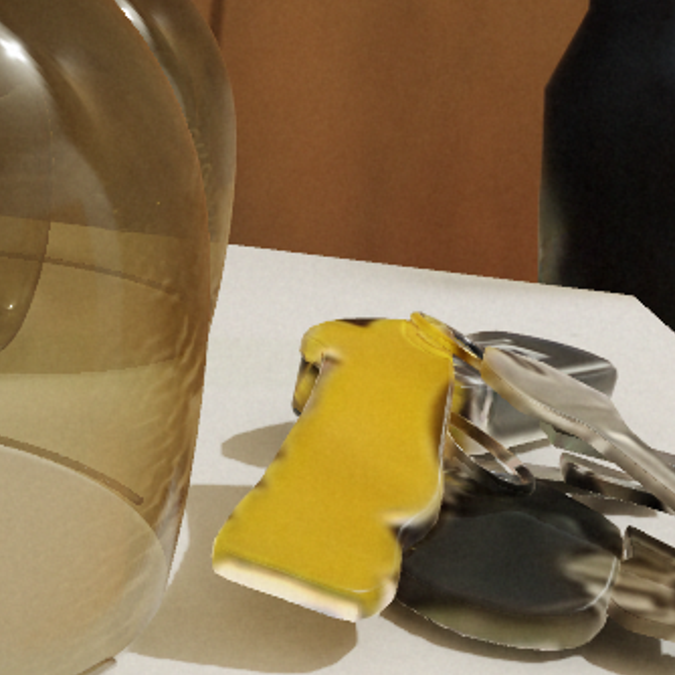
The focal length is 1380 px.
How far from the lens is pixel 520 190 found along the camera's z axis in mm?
893

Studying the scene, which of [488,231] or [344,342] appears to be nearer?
[344,342]

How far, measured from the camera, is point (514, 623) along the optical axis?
165mm

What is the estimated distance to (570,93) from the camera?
1.989 ft

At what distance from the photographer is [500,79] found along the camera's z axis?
87.4 cm

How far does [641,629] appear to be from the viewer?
16.7cm

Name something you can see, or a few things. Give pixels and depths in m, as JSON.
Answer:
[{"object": "standing fan", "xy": [645, 43], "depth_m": 0.593}]

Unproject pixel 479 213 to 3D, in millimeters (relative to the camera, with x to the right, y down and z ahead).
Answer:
(92, -80, 894)

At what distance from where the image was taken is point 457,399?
0.722 feet

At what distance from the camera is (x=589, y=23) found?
24.05 inches

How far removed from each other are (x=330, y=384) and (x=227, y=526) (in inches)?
1.51

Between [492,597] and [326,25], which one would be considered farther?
[326,25]

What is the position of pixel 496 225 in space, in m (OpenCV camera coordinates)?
(0.103, -0.072, 0.897)

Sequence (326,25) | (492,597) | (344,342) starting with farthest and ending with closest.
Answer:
(326,25) > (344,342) > (492,597)

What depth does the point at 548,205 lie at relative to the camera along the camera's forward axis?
0.63 metres

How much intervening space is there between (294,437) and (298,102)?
27.66 inches

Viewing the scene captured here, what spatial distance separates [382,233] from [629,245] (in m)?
0.30

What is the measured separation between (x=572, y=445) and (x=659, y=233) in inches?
16.98
